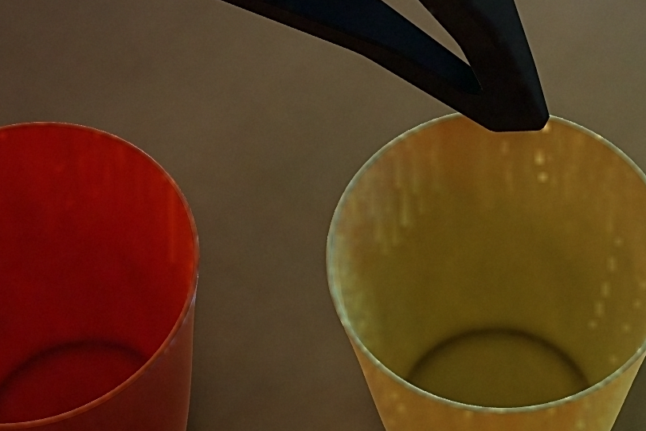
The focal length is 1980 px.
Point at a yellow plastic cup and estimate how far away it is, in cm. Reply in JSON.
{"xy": [553, 280], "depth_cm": 49.0}
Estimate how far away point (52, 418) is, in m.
0.408
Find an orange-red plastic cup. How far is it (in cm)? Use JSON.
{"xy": [69, 252], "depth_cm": 48.4}
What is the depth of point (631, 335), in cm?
46.3
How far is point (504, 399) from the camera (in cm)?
49.8
